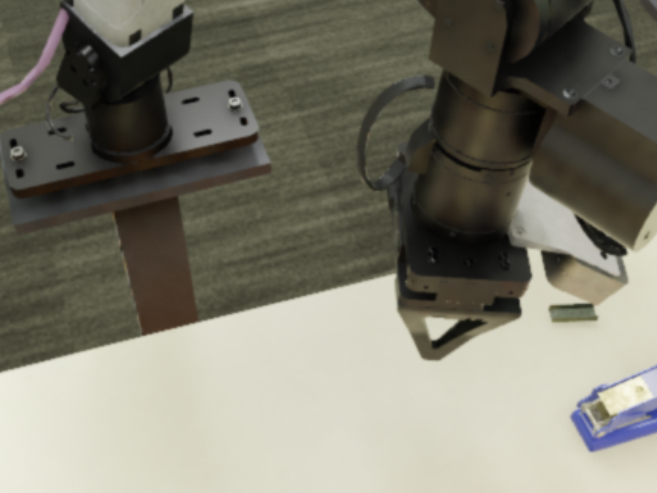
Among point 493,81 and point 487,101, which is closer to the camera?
point 493,81

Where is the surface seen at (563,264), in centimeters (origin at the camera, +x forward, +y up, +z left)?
(55.7, -1.0, -12.8)

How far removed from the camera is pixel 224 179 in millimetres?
841

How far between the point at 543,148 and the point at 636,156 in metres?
0.043

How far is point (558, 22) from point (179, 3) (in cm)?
34.4

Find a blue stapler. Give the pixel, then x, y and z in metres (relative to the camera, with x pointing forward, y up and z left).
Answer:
(650, 391), at (0.671, -0.095, -0.211)

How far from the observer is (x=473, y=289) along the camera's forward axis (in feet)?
1.740

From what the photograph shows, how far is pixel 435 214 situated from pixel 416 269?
0.031m

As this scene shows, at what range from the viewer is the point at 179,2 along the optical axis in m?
0.696

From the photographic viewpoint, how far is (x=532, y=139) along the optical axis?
0.492 m

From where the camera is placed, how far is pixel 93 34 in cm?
68.9

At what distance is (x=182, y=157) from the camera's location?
32.04 inches

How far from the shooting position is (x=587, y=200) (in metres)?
0.458

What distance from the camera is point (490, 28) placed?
0.421 metres

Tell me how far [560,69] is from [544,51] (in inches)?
0.50

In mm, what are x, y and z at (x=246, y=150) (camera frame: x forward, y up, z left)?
(854, 80, 69)

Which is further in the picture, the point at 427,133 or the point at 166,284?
the point at 166,284

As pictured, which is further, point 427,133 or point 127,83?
point 127,83
